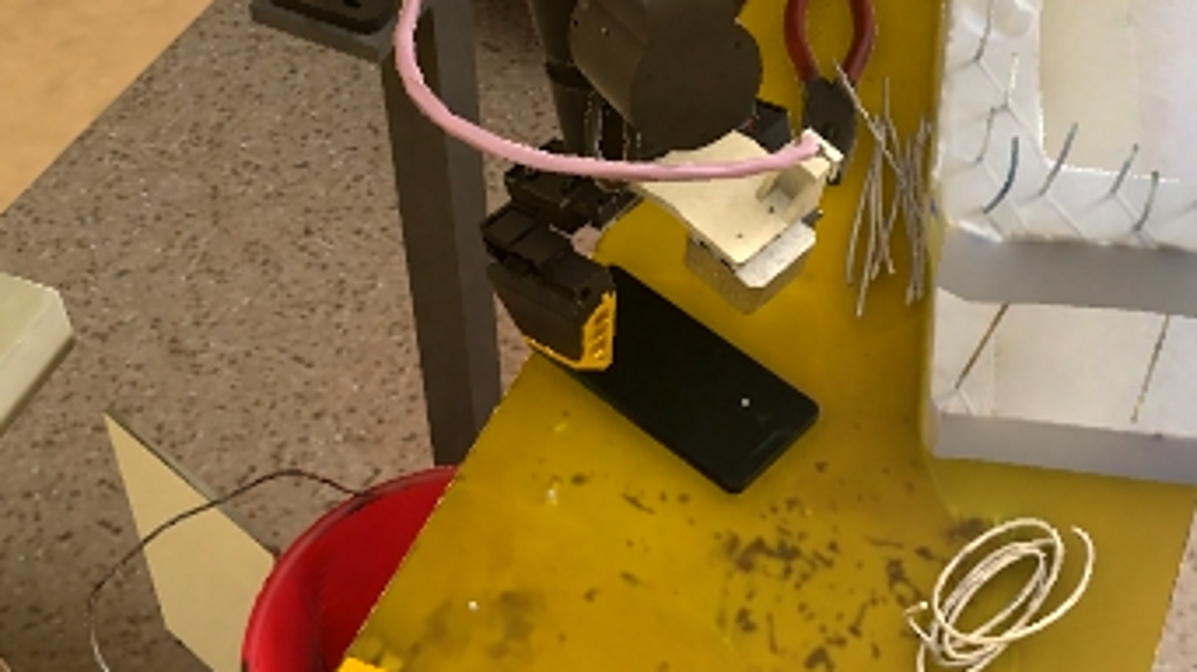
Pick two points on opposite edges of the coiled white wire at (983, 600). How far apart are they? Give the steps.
Real size ≈ 8.9 cm
Edges: (921, 642), (1084, 534)
Apparent size = √((1084 - 921)² + (642 - 534)²) = 196 px
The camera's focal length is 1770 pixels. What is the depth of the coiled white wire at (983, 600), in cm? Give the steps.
Distance from the camera = focal length × real size / apparent size = 1770 × 8.9 / 196 = 80.4 cm
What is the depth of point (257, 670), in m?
1.057
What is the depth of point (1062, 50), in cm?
100.8
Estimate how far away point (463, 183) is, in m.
1.139
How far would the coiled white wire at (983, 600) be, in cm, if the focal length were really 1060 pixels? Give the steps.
Distance from the camera = focal length × real size / apparent size = 1060 × 8.9 / 196 = 48.1 cm
